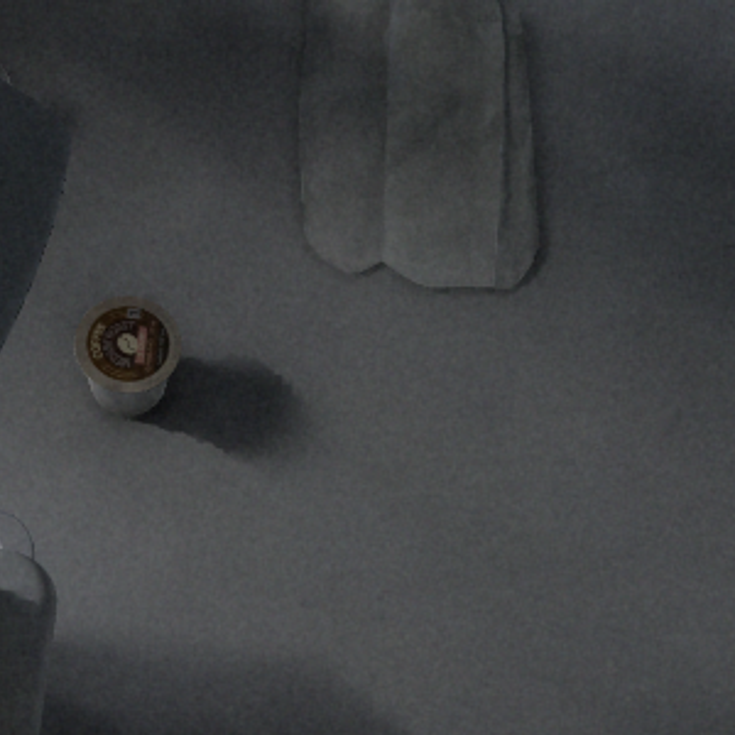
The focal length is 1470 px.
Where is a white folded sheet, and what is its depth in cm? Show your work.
Pixel: (444, 77)
Edges: (298, 144), (533, 144)
Span in the image = 533 − 298 = 235 px
Physical span ≈ 13.0 cm
Distance = focal length × physical span ÷ span in the image = 1470 × 13.0 ÷ 235 = 81.3 cm
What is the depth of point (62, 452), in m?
0.716
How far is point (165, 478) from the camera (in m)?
0.718
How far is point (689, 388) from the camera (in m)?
0.772
